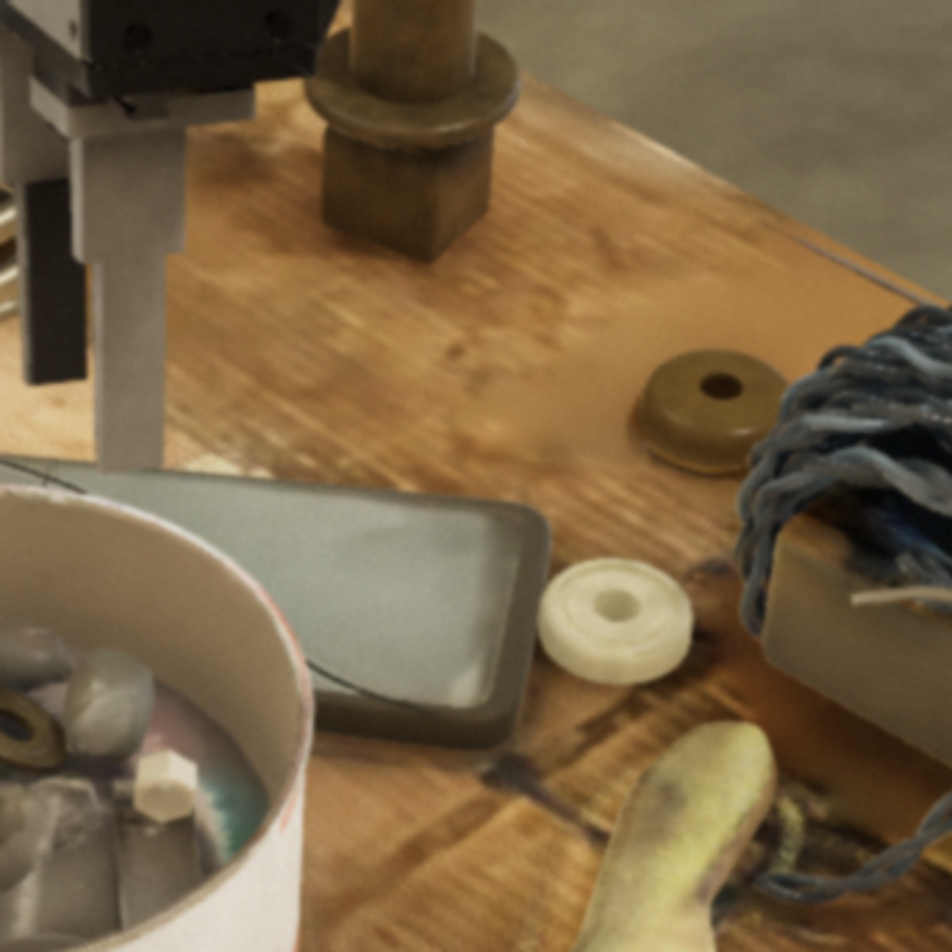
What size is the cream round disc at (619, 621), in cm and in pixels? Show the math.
Physical span ≈ 3.6 cm
Edges: (538, 610), (690, 632)
Span in pixels = √((690 − 538)² + (632 − 610)²) = 154 px
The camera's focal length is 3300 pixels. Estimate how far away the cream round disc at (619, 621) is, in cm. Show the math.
Depth = focal length × physical span / span in pixels = 3300 × 3.6 / 154 = 77.1 cm
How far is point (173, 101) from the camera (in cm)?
61.9
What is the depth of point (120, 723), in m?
0.72
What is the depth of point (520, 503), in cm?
82.4
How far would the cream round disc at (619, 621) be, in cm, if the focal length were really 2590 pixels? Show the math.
Depth = focal length × physical span / span in pixels = 2590 × 3.6 / 154 = 60.5 cm
